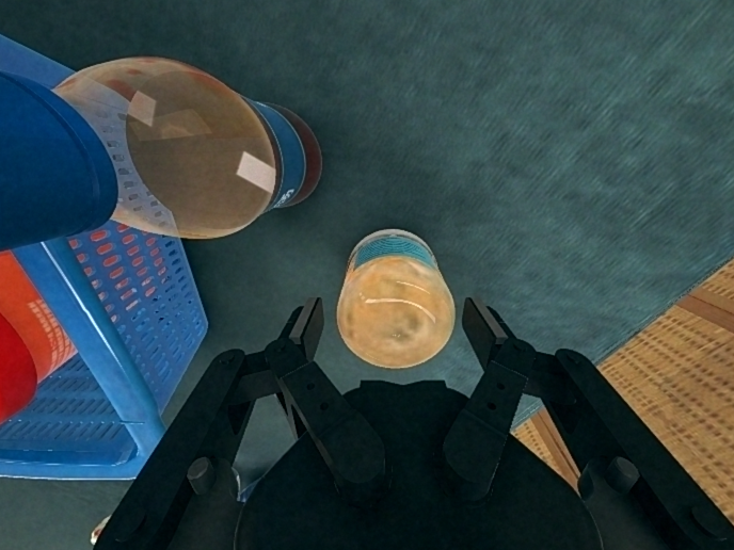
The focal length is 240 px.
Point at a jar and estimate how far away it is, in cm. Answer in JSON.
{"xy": [414, 296], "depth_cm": 11.8}
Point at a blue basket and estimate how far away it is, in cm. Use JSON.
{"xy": [127, 393], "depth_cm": 12.6}
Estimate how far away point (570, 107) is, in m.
0.16
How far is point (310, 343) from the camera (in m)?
0.12
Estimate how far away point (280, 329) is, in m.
0.24
